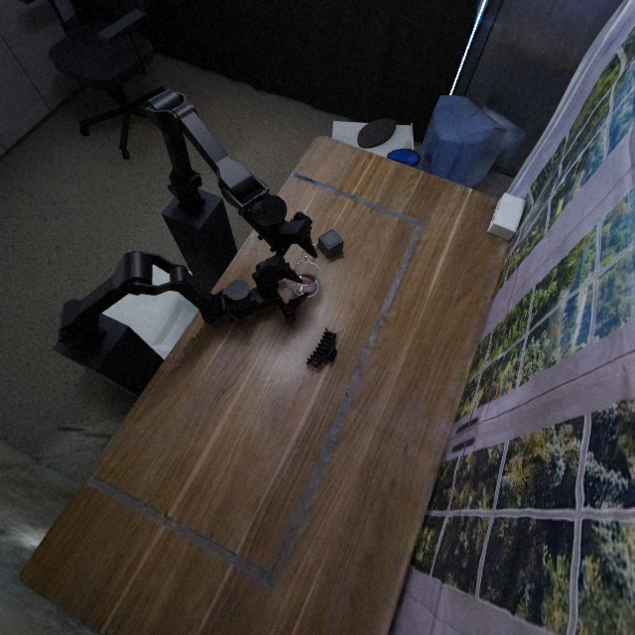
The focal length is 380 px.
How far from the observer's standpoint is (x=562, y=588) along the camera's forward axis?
400mm

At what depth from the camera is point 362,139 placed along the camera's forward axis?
2.13m

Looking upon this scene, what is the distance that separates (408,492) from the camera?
886 mm

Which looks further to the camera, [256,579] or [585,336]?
[256,579]

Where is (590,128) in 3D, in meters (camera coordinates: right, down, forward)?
(0.598, -0.413, 0.836)

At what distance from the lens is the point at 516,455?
600mm

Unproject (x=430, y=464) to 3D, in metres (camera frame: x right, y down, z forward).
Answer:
(0.269, 0.352, 0.913)

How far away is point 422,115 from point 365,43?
1.727 ft

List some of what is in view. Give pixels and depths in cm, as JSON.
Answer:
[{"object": "white box", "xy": [499, 227], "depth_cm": 116.8}, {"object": "dark grey block", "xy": [326, 241], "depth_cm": 111.0}]

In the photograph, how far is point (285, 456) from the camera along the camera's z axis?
911 millimetres

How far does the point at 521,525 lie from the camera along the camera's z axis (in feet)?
1.69

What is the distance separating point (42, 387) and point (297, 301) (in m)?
1.52

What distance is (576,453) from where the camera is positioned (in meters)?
0.46

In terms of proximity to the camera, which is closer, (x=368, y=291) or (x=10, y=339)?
(x=368, y=291)

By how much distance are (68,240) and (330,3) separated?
6.385 ft

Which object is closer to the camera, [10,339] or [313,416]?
[313,416]

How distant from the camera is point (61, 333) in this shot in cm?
92.8

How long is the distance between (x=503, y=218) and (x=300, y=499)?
3.247 feet
